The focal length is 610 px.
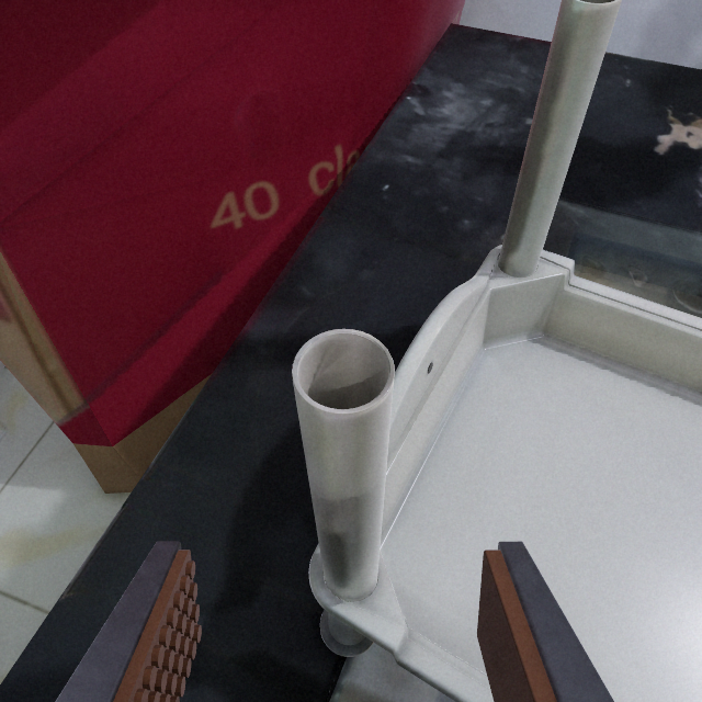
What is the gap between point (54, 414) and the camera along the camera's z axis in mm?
730

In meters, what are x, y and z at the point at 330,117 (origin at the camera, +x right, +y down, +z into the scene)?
(-0.022, -0.249, 0.657)

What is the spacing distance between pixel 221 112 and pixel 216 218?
0.119 meters

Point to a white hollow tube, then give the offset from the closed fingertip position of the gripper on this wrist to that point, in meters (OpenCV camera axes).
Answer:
(330, 383), offset (-0.004, -0.035, 0.064)

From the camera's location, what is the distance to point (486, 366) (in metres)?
0.450

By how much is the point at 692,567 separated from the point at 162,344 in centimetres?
57.1

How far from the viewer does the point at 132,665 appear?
0.286ft

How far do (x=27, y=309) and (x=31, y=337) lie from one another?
4.0 centimetres

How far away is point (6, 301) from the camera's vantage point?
0.611 metres

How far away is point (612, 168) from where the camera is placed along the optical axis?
638mm

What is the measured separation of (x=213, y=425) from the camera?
46.0 cm

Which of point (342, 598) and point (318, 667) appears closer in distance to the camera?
point (342, 598)

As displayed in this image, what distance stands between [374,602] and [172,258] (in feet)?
1.572

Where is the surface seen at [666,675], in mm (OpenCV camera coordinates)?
(169, 174, 329)

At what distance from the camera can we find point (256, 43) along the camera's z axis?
1.805 ft

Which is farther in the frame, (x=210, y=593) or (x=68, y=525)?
(x=68, y=525)

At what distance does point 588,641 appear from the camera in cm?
33.9

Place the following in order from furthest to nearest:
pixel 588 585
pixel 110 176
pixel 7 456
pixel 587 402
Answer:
pixel 7 456, pixel 110 176, pixel 587 402, pixel 588 585
